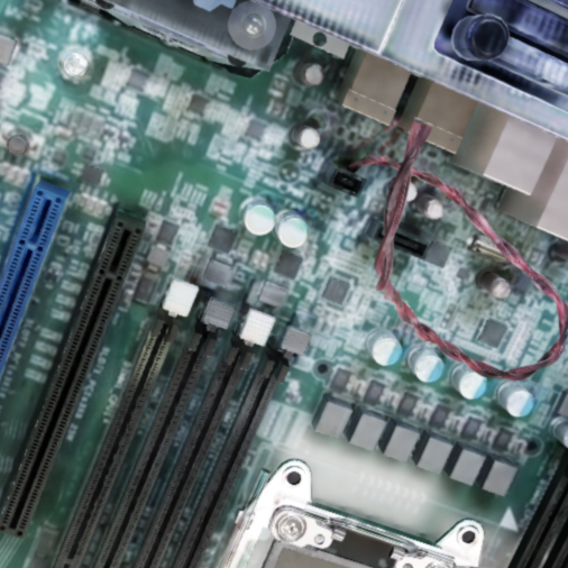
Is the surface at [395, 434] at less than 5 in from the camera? No
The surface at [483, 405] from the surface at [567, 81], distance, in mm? 181 mm
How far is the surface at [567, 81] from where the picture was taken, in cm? 10.6 cm
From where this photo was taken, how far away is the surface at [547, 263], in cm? 26.8 cm
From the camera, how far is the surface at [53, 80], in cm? 24.2 cm
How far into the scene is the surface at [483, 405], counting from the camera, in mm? 276 mm
